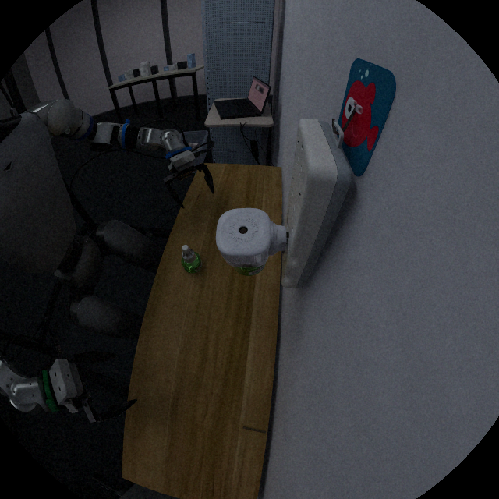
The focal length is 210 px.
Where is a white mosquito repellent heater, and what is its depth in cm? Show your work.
Location: (274, 237)
Endpoints: (252, 208), (252, 267)
Apparent size = 267 − 208 = 59 px
Physical size ≈ 6.2 cm
Distance from the camera = focal length × physical size / apparent size = 210 × 6.2 / 59 = 22.1 cm
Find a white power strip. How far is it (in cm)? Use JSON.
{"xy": [314, 223], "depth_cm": 14.4}
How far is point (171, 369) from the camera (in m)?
0.35
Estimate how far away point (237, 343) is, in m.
0.39
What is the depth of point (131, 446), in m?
0.24
